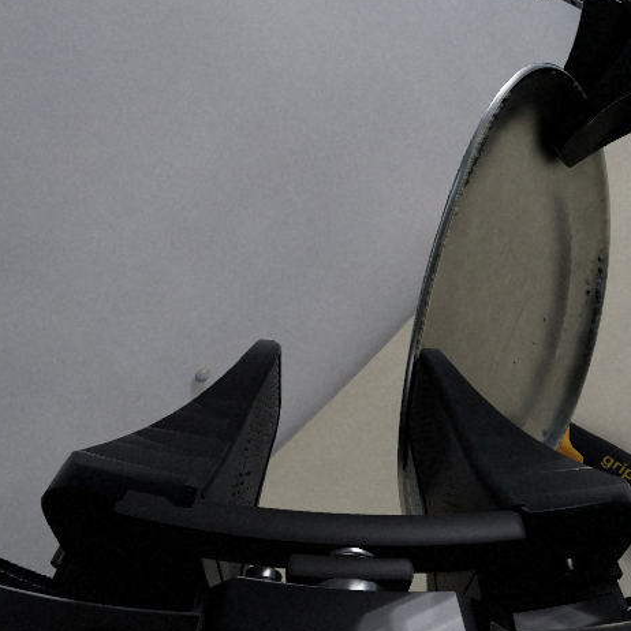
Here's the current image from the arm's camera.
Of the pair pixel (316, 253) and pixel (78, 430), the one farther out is pixel (316, 253).
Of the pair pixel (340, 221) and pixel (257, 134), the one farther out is pixel (340, 221).
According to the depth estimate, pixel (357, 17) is 40 centimeters from the camera.
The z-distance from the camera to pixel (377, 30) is 42 centimeters.
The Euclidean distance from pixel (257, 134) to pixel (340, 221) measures 12 centimeters.
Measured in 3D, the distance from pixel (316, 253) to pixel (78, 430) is 28 centimeters.
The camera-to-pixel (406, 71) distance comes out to 45 centimeters.
